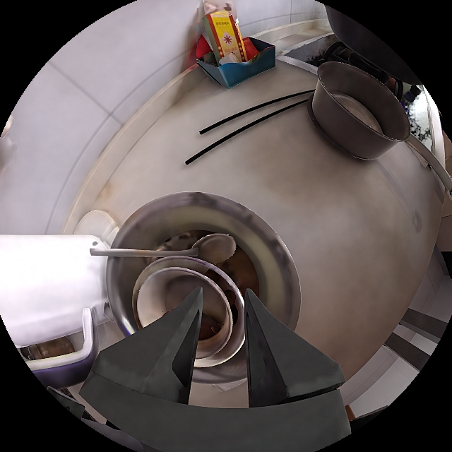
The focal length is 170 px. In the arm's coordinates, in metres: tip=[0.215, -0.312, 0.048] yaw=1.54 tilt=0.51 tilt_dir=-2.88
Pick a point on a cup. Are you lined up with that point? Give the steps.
Cup: pixel (151, 307)
Spot straight below the gripper: (238, 272)
Offset right in the image ≈ -0.101 m
Offset up in the image ≈ -0.050 m
Image right, in the arm's axes = (cos(yaw), sin(yaw)) = (cos(1.54), sin(1.54)) = (0.031, 1.000)
Image up, in the arm's axes = (-sin(yaw), cos(yaw)) = (-1.000, 0.031)
Move = offset right × image right + offset up × image up = -0.101 × (0.031, 1.000) + (-0.050) × (-1.000, 0.031) = (0.047, -0.103) m
Target = tip + move = (0.215, -0.312) + (0.047, -0.103) = (0.262, -0.415) m
Distance to move = √(0.047² + (-0.103)²) = 0.113 m
Lined up (within 0.02 m)? 0.113 ≥ 0.02, so no
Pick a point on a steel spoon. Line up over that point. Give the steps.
Steel spoon: pixel (224, 249)
Spot straight below the gripper: (238, 272)
Offset right in the image ≈ -0.019 m
Offset up in the image ≈ 0.027 m
Image right, in the arm's axes = (cos(yaw), sin(yaw)) = (cos(1.54), sin(1.54)) = (0.031, 1.000)
Image up, in the arm's axes = (-sin(yaw), cos(yaw)) = (-1.000, 0.031)
Move = offset right × image right + offset up × image up = -0.019 × (0.031, 1.000) + 0.027 × (-1.000, 0.031) = (-0.028, -0.018) m
Target = tip + move = (0.215, -0.312) + (-0.028, -0.018) = (0.187, -0.330) m
Distance to move = √((-0.028)² + (-0.018)²) = 0.033 m
Lined up before the move (within 0.02 m)? 0.033 ≥ 0.02, so no
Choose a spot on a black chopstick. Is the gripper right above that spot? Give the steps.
Black chopstick: pixel (237, 115)
Spot straight below the gripper: (238, 272)
Offset right in the image ≈ -0.006 m
Offset up in the image ≈ 0.230 m
Image right, in the arm's axes = (cos(yaw), sin(yaw)) = (cos(1.54), sin(1.54)) = (0.031, 1.000)
Image up, in the arm's axes = (-sin(yaw), cos(yaw)) = (-1.000, 0.031)
Move = offset right × image right + offset up × image up = -0.006 × (0.031, 1.000) + 0.230 × (-1.000, 0.031) = (-0.230, 0.001) m
Target = tip + move = (0.215, -0.312) + (-0.230, 0.001) = (-0.015, -0.311) m
Distance to move = √((-0.230)² + 0.001²) = 0.230 m
Lined up (within 0.02 m)? 0.230 ≥ 0.02, so no
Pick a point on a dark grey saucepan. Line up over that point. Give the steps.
Dark grey saucepan: pixel (346, 121)
Spot straight below the gripper: (238, 272)
Offset right in the image ≈ 0.137 m
Offset up in the image ≈ 0.180 m
Image right, in the arm's axes = (cos(yaw), sin(yaw)) = (cos(1.54), sin(1.54)) = (0.031, 1.000)
Image up, in the arm's axes = (-sin(yaw), cos(yaw)) = (-1.000, 0.031)
Move = offset right × image right + offset up × image up = 0.137 × (0.031, 1.000) + 0.180 × (-1.000, 0.031) = (-0.176, 0.143) m
Target = tip + move = (0.215, -0.312) + (-0.176, 0.143) = (0.039, -0.169) m
Distance to move = √((-0.176)² + 0.143²) = 0.227 m
Lined up before the move (within 0.02 m)? 0.227 ≥ 0.02, so no
